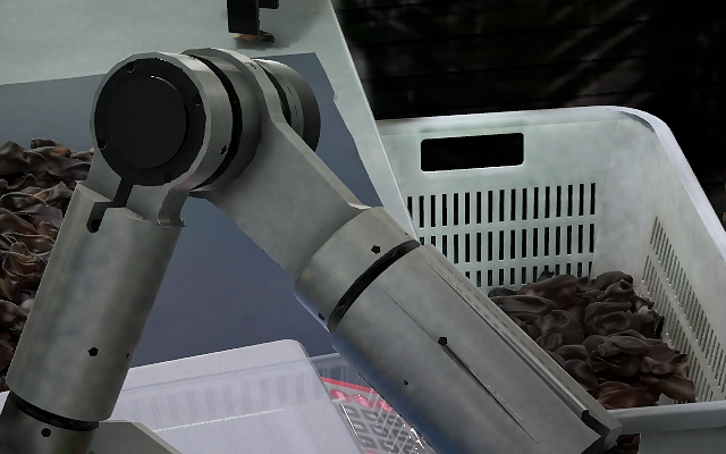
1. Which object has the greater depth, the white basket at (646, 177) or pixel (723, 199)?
pixel (723, 199)
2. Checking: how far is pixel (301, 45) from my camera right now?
2.04 metres
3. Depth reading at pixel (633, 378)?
2.24 metres
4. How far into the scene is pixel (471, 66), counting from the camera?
2.97 metres
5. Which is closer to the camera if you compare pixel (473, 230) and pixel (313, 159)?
pixel (313, 159)
